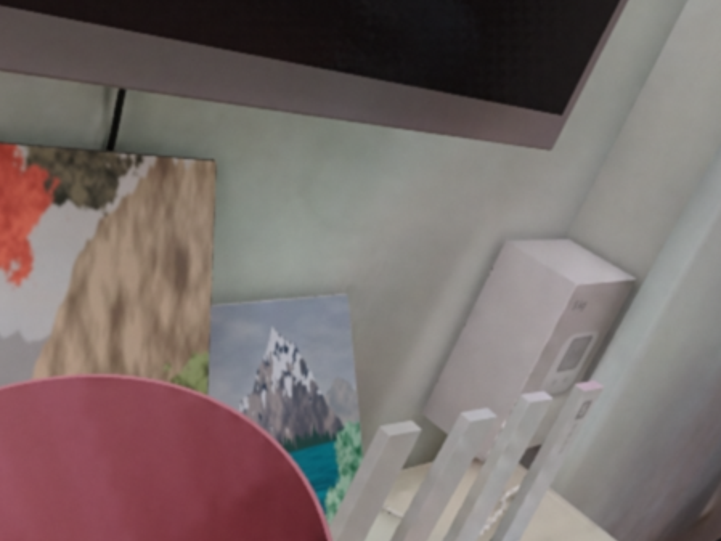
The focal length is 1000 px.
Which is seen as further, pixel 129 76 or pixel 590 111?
pixel 590 111

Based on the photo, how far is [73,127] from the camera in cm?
47.7

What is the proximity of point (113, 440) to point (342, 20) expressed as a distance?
23.1cm

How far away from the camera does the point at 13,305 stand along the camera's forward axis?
0.453 meters

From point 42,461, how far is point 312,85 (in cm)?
22.6

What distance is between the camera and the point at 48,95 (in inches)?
18.05

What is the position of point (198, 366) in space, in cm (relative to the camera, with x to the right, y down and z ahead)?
(-9.0, 5.3, 54.3)

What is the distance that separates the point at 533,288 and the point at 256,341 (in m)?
0.281

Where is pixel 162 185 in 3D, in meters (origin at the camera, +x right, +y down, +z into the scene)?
(-0.103, -0.044, 0.515)

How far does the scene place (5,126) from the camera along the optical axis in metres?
0.450

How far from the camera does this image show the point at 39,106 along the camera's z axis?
458mm

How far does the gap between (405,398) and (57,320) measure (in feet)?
1.468

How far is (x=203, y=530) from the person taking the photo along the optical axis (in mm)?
272

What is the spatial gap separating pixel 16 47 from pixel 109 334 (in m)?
0.204

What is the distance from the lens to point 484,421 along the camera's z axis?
542mm

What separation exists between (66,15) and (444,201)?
450mm

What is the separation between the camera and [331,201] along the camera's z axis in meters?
0.653

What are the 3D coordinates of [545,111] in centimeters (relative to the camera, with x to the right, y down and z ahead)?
(10.2, -8.8, 57.1)

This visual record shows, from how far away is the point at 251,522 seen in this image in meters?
0.256
